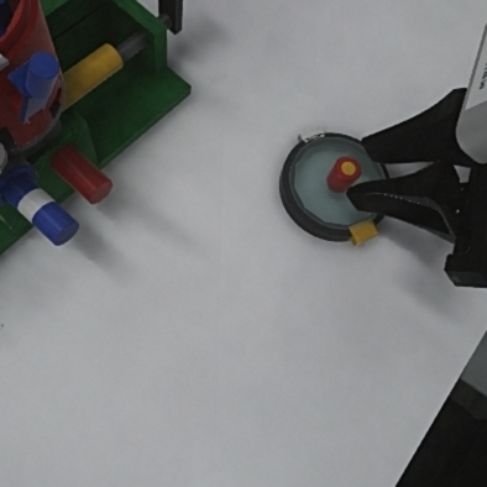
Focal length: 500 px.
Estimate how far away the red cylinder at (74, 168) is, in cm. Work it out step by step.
Real size ≈ 3.6 cm
Endpoints: (56, 152), (105, 196)
Apparent size = √((105 − 56)² + (196 − 152)²) = 66 px
Distance = focal length × real size / apparent size = 500 × 3.6 / 66 = 27.3 cm
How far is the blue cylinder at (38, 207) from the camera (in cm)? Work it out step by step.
Real size ≈ 4.1 cm
Endpoints: (8, 179), (71, 238)
Apparent size = √((71 − 8)² + (238 − 179)²) = 86 px
Distance = focal length × real size / apparent size = 500 × 4.1 / 86 = 23.8 cm
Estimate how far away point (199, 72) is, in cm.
38.5
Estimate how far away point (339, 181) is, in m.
0.340
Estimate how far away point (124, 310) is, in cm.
32.0
